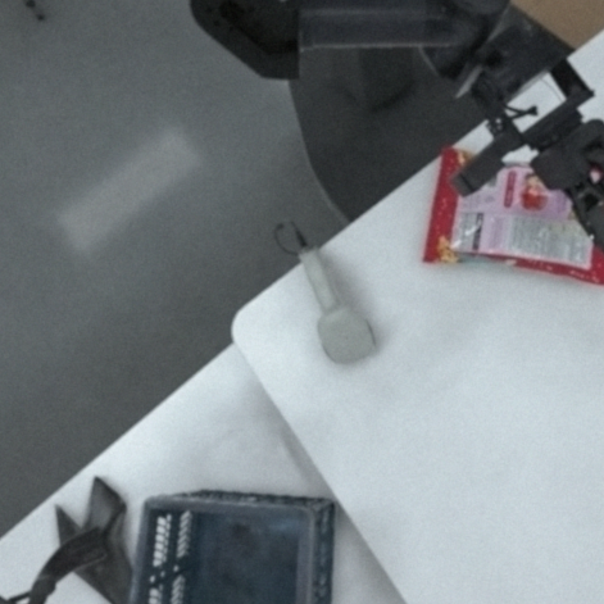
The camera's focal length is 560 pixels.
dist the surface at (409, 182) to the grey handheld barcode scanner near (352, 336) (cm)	25.7
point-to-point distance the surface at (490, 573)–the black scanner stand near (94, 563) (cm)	52.3
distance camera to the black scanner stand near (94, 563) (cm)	80.4
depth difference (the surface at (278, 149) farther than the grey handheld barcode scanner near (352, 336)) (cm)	102.6
